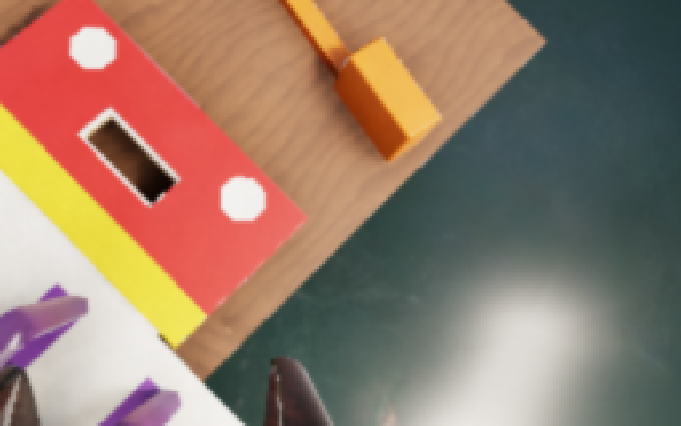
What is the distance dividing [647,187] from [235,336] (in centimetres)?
20.8

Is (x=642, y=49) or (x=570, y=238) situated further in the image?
(x=642, y=49)

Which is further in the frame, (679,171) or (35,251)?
(679,171)

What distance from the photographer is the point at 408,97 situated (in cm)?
20.0

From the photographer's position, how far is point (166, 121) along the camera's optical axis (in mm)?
182

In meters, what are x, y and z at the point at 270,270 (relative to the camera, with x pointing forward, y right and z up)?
(0.197, -0.019, -0.016)

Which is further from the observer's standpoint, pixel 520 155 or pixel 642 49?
pixel 642 49

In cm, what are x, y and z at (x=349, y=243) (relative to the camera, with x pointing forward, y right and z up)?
(28.0, 0.3, -1.2)

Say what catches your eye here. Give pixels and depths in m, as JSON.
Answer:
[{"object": "orange stick", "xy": [389, 89], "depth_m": 0.199}]

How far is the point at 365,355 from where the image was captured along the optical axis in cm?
27.0

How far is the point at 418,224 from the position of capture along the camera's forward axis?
289mm

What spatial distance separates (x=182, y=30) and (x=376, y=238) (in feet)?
0.370

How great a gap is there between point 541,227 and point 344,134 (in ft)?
0.399

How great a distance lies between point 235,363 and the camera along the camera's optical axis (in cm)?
25.6

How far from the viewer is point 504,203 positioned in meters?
0.301

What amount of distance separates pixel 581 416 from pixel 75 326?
0.202 metres

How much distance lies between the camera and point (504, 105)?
31.3 cm

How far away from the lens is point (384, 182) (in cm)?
21.3
